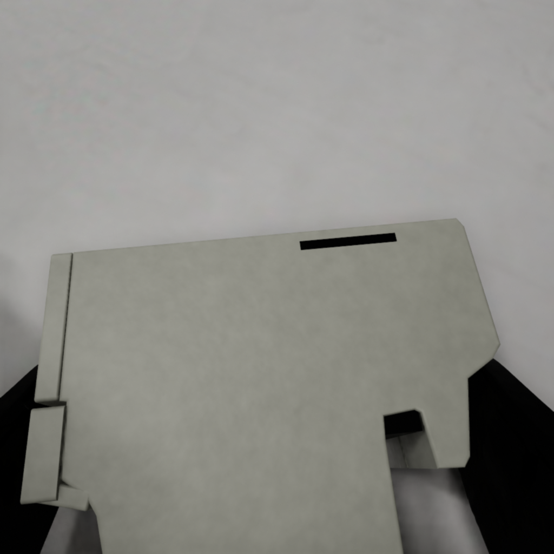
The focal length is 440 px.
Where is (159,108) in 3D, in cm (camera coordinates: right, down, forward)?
(-3.8, -5.5, 14.2)

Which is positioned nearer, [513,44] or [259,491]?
[259,491]

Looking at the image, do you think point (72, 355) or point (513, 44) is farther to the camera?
point (513, 44)

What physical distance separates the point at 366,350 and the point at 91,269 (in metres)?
0.051

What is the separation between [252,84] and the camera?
145mm

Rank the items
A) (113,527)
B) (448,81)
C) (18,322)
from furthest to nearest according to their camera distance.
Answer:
(448,81) > (18,322) > (113,527)

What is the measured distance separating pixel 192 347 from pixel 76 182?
3.34 inches

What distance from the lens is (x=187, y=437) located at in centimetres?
6.8

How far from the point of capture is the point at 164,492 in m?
0.065

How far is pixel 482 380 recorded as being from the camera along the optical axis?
3.22 inches

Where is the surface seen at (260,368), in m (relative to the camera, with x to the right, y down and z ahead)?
(-0.003, 0.015, 0.072)

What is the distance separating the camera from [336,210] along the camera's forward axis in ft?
0.419

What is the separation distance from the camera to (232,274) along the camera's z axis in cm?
7.9

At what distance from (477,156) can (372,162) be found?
0.033 m

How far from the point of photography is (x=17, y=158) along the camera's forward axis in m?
0.135

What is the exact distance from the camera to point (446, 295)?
77 millimetres

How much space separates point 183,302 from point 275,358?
0.019 m
